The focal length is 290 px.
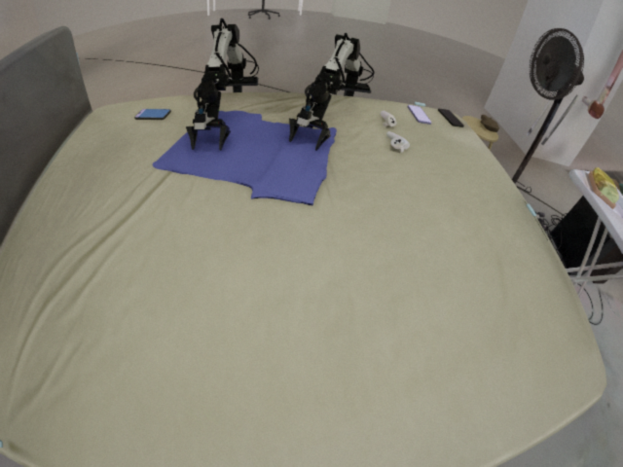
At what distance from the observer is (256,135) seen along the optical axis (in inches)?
39.22

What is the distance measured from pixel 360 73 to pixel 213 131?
786 millimetres

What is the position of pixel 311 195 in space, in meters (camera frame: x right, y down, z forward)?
(-0.001, -0.109, 0.822)

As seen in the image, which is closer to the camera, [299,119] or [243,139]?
[299,119]

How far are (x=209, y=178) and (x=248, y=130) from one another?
0.930ft

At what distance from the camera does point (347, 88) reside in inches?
53.01

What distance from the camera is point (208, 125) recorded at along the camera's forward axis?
858mm

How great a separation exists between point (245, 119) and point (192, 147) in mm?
265

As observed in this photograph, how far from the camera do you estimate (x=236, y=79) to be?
49.39 inches

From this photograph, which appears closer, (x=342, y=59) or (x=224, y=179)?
(x=224, y=179)

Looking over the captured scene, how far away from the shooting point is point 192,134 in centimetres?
86.6

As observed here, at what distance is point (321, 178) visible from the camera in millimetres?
876

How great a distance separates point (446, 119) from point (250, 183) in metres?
1.078

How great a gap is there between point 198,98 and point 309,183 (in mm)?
422

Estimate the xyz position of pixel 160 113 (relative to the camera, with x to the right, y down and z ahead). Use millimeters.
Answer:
(-640, -508, 1045)

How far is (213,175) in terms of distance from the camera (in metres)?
0.847

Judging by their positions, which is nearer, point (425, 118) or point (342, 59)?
point (342, 59)

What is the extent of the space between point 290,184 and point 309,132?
298 mm

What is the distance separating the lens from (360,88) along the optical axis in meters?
1.350

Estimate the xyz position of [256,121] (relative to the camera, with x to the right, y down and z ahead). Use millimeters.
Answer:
(-211, -432, 1050)

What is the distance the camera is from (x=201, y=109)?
2.557 ft
